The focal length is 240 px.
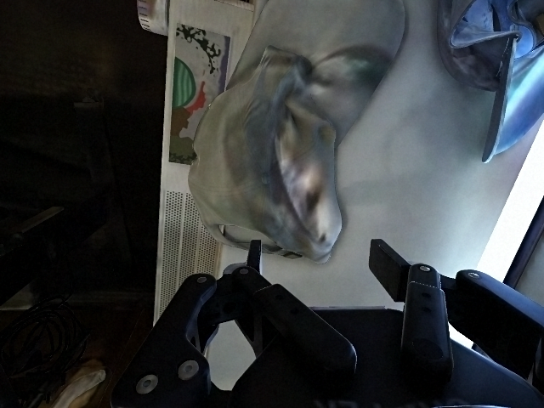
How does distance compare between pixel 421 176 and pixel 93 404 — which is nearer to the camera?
pixel 421 176

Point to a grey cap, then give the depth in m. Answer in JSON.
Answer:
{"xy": [246, 171], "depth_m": 0.204}

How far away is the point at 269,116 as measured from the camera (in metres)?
0.21

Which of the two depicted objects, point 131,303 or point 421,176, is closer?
point 421,176

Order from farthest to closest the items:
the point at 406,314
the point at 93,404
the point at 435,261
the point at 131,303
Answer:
1. the point at 131,303
2. the point at 93,404
3. the point at 435,261
4. the point at 406,314

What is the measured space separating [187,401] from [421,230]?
34.4 centimetres

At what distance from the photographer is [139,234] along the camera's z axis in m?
1.04

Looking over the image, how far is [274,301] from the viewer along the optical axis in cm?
8.6

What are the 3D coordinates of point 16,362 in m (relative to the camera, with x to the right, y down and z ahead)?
(-0.441, 0.274, 0.417)

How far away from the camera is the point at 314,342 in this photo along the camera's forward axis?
6.8 cm

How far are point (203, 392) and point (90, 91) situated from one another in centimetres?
103.2

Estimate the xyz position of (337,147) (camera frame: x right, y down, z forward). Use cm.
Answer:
(7.3, -6.3, 26.8)

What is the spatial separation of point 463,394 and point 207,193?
197 mm

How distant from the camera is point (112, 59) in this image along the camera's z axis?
2.757ft

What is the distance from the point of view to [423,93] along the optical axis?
10.49 inches

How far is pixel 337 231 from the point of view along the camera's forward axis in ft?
0.92

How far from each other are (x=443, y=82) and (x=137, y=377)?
1.155 feet

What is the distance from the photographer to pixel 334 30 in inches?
8.42
